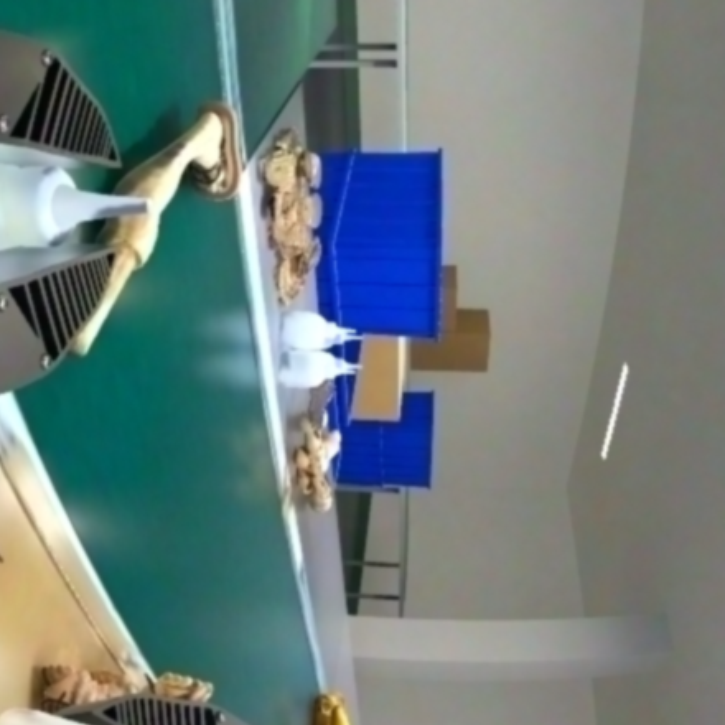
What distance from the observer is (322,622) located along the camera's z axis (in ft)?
4.52

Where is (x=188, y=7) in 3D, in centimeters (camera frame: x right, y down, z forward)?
(-14.2, -27.7, 48.5)

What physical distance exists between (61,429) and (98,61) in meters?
0.21

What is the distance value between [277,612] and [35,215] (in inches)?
35.22

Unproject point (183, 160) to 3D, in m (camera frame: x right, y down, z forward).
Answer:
(-0.120, -0.131, 0.433)

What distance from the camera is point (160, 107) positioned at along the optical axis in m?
0.46

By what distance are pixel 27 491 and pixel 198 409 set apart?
0.926 feet

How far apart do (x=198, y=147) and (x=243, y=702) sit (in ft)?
2.12

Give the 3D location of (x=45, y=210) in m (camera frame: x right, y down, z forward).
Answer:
(-0.080, -0.035, 0.158)

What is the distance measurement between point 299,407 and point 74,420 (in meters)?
0.69

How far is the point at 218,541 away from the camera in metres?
0.67

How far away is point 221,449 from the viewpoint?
674 millimetres

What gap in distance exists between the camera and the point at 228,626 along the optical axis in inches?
27.87

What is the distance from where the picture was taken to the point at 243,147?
67.0 centimetres

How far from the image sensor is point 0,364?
0.409ft

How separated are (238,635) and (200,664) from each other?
5.36 inches

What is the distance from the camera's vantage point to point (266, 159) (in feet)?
2.40

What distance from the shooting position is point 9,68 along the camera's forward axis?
0.11 meters
